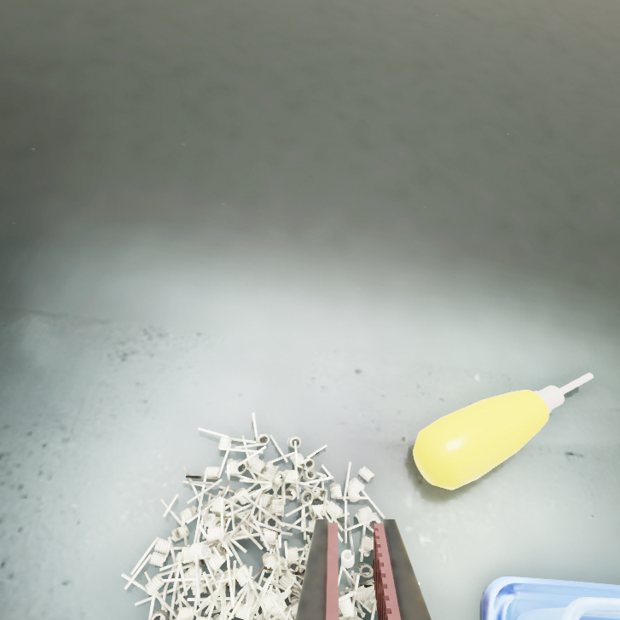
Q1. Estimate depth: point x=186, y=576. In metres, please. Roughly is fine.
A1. Roughly 0.13 m.

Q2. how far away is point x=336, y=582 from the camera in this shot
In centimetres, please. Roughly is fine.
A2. Roughly 11 cm.

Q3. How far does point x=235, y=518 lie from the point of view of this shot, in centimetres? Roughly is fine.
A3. Roughly 14 cm.

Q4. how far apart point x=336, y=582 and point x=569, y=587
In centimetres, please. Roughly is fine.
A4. Roughly 10 cm.

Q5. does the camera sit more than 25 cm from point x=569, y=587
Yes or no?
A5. No.

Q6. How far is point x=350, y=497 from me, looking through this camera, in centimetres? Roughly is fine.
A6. Roughly 15 cm.

